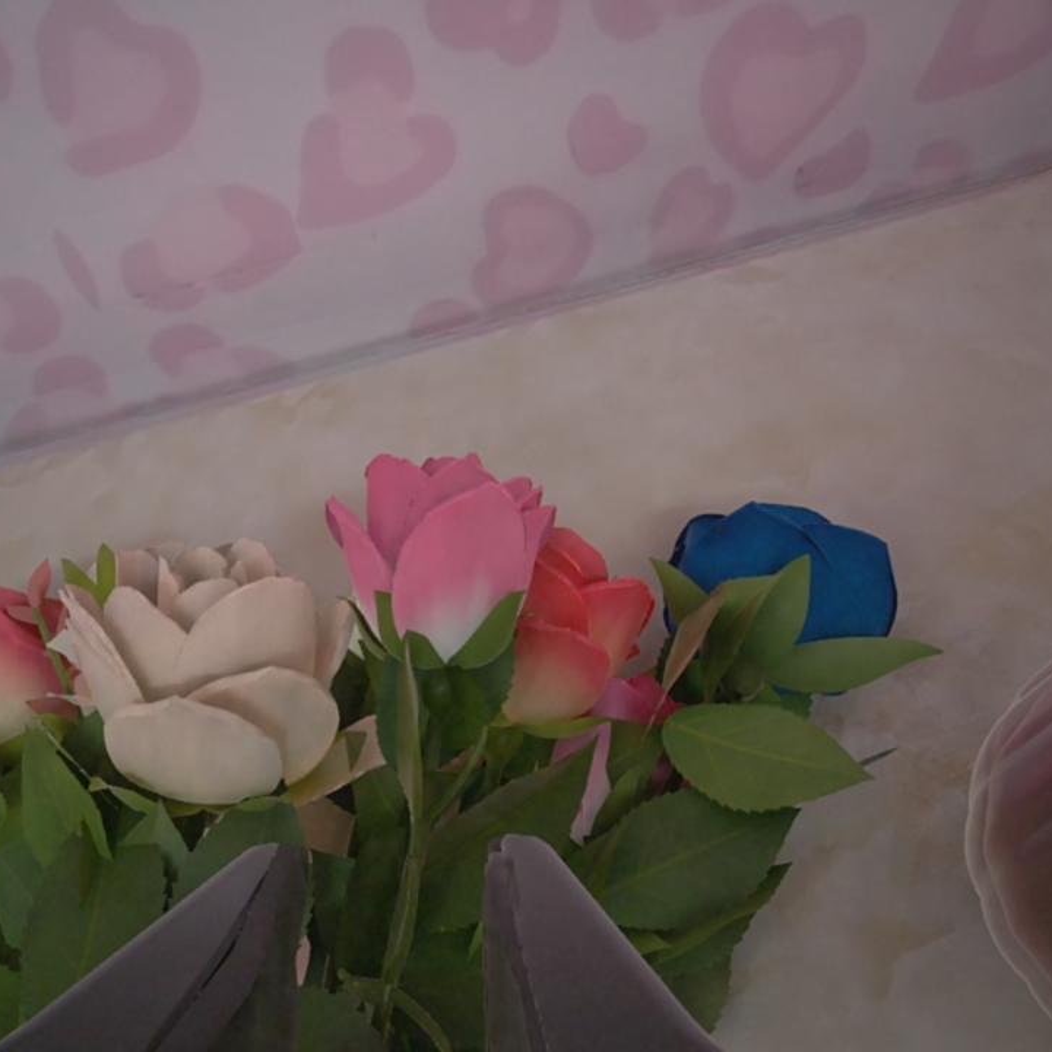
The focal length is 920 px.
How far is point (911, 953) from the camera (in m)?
0.226
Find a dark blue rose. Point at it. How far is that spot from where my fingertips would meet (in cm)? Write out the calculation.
Where the fingertips would meet: at (406, 920), depth ≈ 7.5 cm
Dark blue rose: at (734, 633), depth ≈ 21.9 cm
Ahead = object depth − fingertip depth = 21.9 − 7.5 = 14.4 cm
Right of the fingertips ≈ 7.1 cm
Down from the fingertips ≈ -0.7 cm
Distance = √(ahead² + right² + down²) = √(14.4² + 7.1² + (-0.7)²) = 16.1 cm
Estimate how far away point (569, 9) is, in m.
0.351
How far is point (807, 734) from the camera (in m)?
0.212
